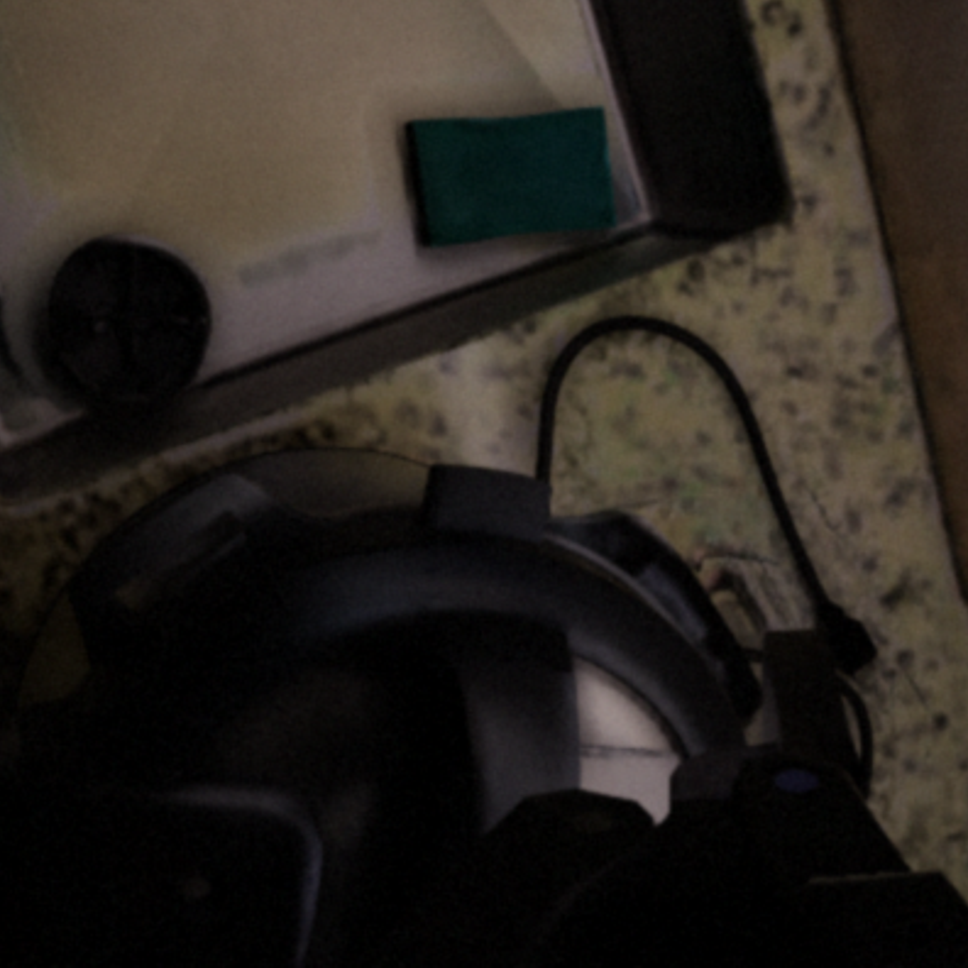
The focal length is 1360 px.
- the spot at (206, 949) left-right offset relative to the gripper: 15.6 cm to the left
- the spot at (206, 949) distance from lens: 35.0 cm
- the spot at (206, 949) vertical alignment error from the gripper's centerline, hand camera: 13.8 cm down
